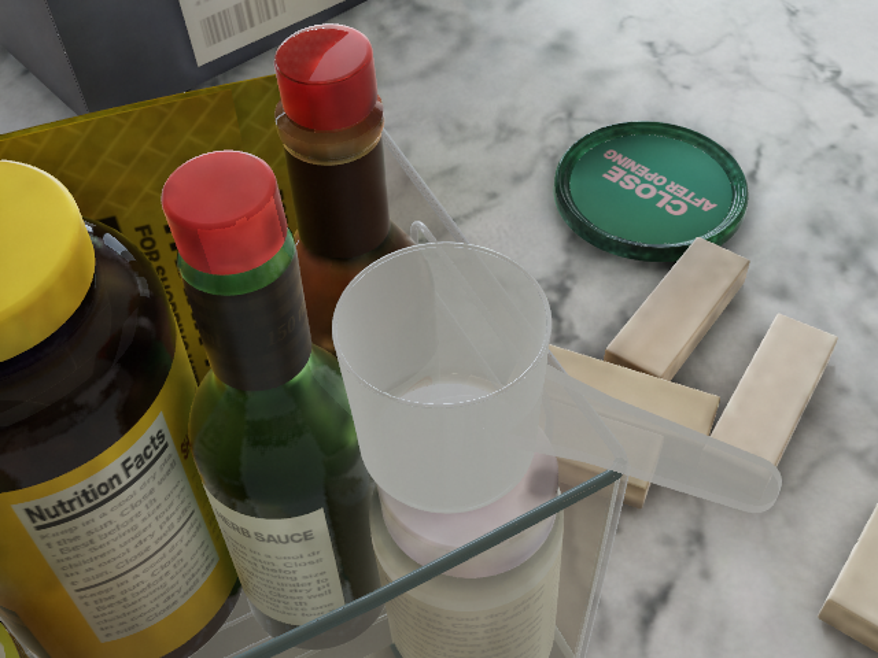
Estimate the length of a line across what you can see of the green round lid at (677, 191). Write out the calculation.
Real span ≈ 8.7 cm
Edge pixels: (553, 191), (748, 191)
Span in pixels = 748 - 553 = 195 px
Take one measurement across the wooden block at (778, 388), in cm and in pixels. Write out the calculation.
Real span ≈ 2.5 cm
Edge pixels: (745, 372), (807, 403)
Span in pixels = √((807 - 745)² + (403 - 372)²) = 69 px
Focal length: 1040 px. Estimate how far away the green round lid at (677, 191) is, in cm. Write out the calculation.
Distance = focal length · real span / span in pixels = 1040 · 8.7 / 195 = 46.4 cm
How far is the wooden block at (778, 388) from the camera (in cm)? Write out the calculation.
Distance = focal length · real span / span in pixels = 1040 · 2.5 / 69 = 37.7 cm
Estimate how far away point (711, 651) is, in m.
0.34
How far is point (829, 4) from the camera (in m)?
0.57
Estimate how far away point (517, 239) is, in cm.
46.1
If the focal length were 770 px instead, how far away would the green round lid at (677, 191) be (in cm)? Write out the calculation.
Distance = focal length · real span / span in pixels = 770 · 8.7 / 195 = 34.4 cm
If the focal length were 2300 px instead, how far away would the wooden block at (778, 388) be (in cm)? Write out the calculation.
Distance = focal length · real span / span in pixels = 2300 · 2.5 / 69 = 83.3 cm
